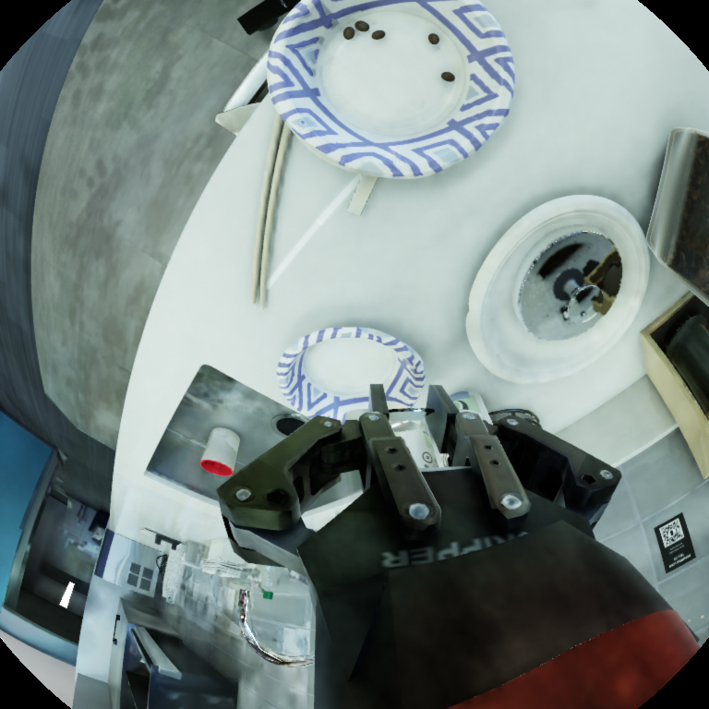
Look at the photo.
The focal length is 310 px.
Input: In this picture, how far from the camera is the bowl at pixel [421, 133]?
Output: 17.5 centimeters.
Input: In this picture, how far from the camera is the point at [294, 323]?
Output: 30.6 centimeters.
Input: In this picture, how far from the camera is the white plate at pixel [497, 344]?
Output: 30.6 centimeters.
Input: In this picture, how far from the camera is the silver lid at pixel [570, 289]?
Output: 24.1 centimeters.
